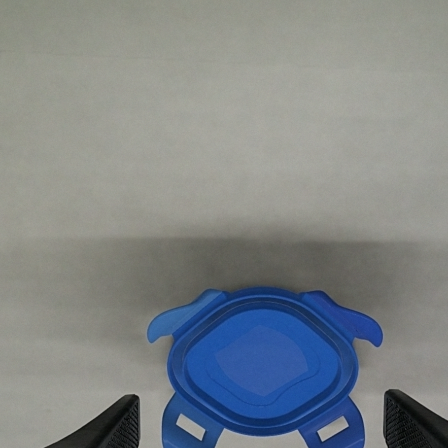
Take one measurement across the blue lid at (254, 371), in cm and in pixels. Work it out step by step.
True size ≈ 9.0 cm
Edges: (167, 371), (358, 371)
Size in the image = 358 - 167 = 191 px
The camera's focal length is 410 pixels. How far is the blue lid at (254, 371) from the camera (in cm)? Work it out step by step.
Depth = focal length · true size / size in the image = 410 · 9.0 / 191 = 19.3 cm
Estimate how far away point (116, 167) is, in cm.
15.5
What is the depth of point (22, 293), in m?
0.182
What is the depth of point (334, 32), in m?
0.133
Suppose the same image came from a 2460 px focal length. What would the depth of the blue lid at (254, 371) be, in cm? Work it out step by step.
Depth = focal length · true size / size in the image = 2460 · 9.0 / 191 = 115.9 cm
